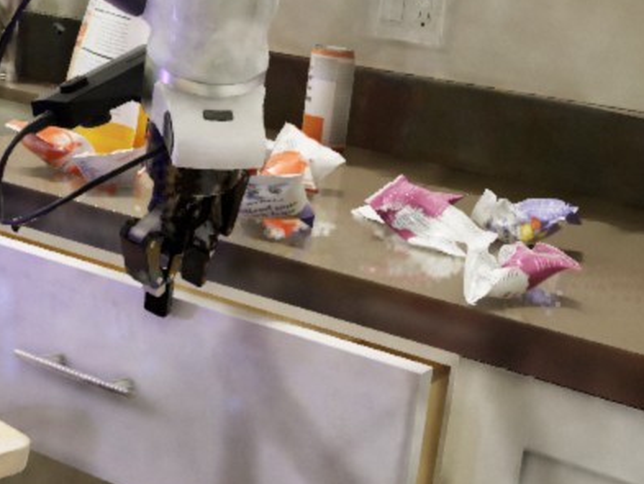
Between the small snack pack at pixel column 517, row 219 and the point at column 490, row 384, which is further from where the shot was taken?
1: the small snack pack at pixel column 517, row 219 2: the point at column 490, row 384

1: the small snack pack at pixel column 517, row 219

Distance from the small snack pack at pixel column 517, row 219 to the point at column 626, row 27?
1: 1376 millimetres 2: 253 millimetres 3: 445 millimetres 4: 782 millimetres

3: 445 millimetres

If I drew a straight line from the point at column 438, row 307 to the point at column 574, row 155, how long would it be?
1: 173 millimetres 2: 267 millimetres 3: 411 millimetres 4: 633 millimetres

4: 633 millimetres

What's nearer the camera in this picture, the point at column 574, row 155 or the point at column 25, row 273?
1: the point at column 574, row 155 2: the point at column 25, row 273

2: the point at column 25, row 273

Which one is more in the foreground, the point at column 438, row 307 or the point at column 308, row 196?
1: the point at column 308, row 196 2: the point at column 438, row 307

2: the point at column 438, row 307

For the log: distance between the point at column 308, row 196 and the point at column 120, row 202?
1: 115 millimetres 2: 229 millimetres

2: 229 millimetres

